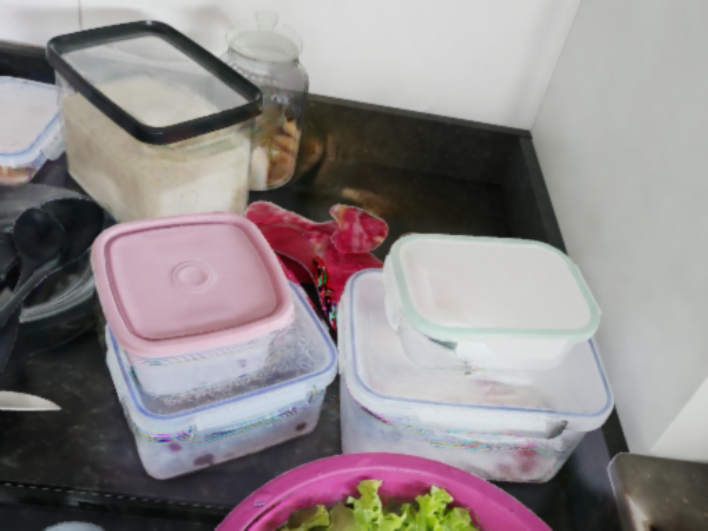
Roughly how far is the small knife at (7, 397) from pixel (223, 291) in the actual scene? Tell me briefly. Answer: About 164 mm, straight-line.
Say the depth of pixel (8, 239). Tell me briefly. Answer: That's 770 mm.
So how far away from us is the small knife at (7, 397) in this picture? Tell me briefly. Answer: Depth: 483 mm.
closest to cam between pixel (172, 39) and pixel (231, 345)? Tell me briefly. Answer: Looks like pixel (231, 345).
